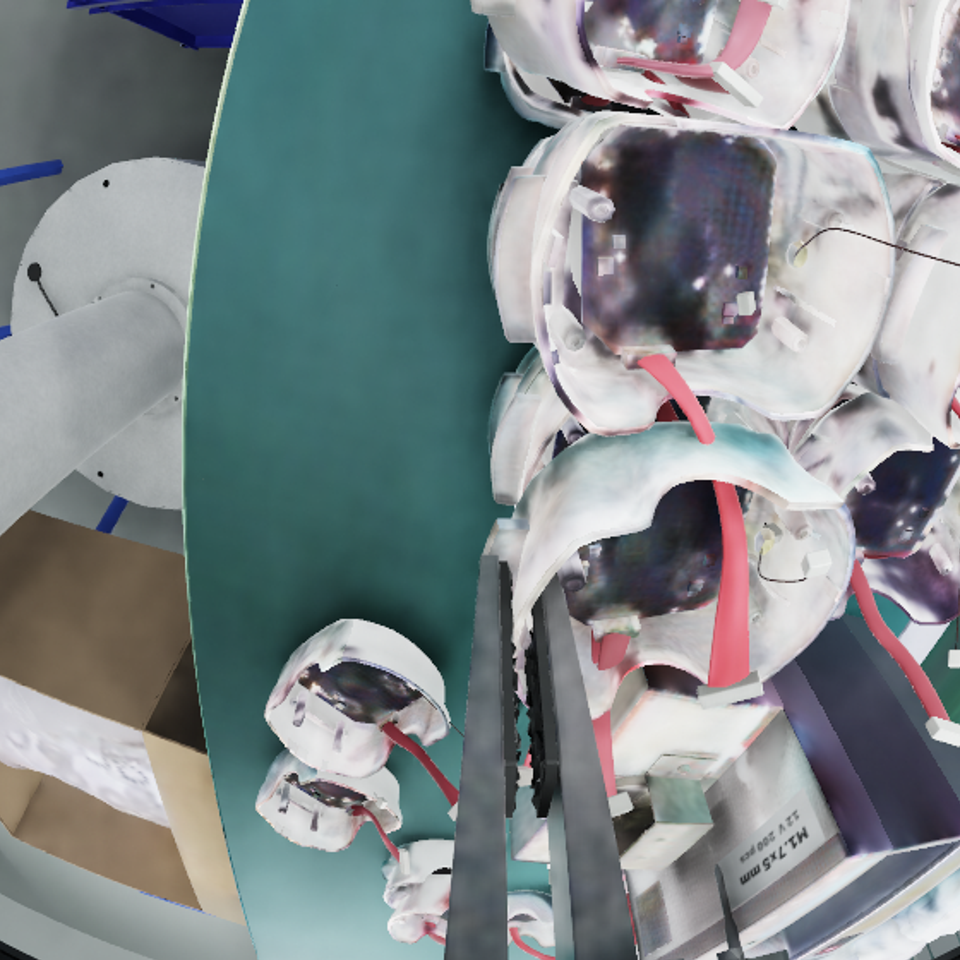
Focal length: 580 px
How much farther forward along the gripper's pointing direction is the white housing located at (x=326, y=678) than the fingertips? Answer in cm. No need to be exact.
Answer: 8 centimeters
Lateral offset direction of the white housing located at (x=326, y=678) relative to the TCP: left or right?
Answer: left
